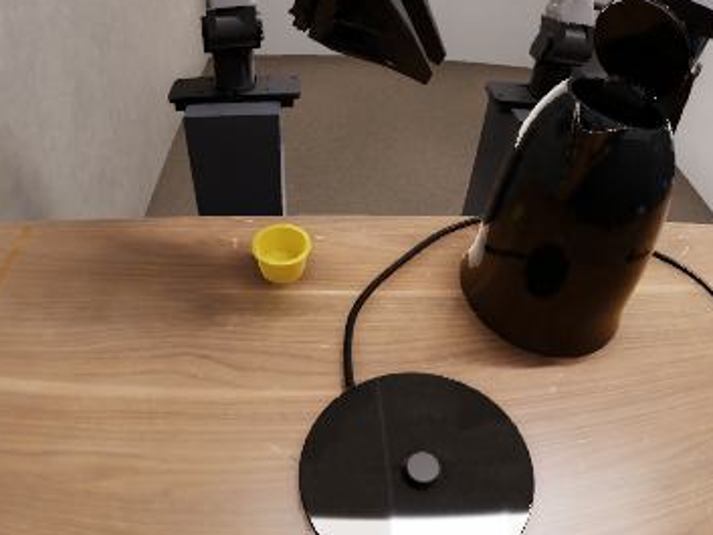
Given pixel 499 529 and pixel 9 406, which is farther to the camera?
pixel 9 406

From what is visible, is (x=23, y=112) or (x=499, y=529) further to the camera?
(x=23, y=112)

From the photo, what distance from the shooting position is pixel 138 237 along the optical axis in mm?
514

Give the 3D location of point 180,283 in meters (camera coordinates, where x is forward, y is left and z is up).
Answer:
(0.473, 0.166, -0.015)

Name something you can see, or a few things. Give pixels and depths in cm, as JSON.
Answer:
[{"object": "black kettle", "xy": [570, 186], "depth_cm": 34.7}, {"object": "yellow cup", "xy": [279, 259], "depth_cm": 49.9}]

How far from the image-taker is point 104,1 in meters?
1.263

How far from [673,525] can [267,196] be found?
703 mm

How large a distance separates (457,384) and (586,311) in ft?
0.406

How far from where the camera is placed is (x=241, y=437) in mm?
371

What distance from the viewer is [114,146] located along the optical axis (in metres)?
1.476

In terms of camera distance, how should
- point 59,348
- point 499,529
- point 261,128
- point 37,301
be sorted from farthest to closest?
point 261,128 > point 37,301 > point 59,348 > point 499,529

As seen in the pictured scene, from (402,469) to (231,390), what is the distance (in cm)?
14.8

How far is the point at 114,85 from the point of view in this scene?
4.694 feet

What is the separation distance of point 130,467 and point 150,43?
1834 millimetres

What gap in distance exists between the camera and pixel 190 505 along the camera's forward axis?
1.076 ft

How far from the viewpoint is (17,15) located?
0.824 metres

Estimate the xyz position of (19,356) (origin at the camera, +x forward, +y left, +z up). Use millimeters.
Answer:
(397, 304, -81)

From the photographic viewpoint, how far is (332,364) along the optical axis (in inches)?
16.68
